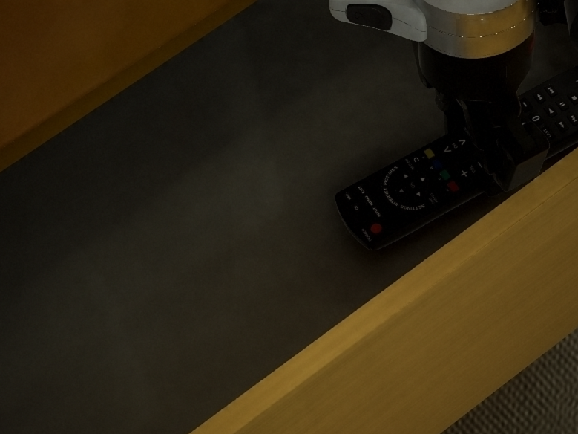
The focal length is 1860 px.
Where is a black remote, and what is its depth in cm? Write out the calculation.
Pixel: (449, 180)
Edge pixels: (397, 160), (430, 221)
Apparent size = √((430 - 397)² + (221 - 160)²) = 69 px
True size ≈ 5.1 cm
Depth = focal length × true size / apparent size = 1860 × 5.1 / 69 = 137.5 cm
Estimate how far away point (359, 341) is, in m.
1.091
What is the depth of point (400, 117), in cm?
137.4
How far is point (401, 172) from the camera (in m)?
1.302
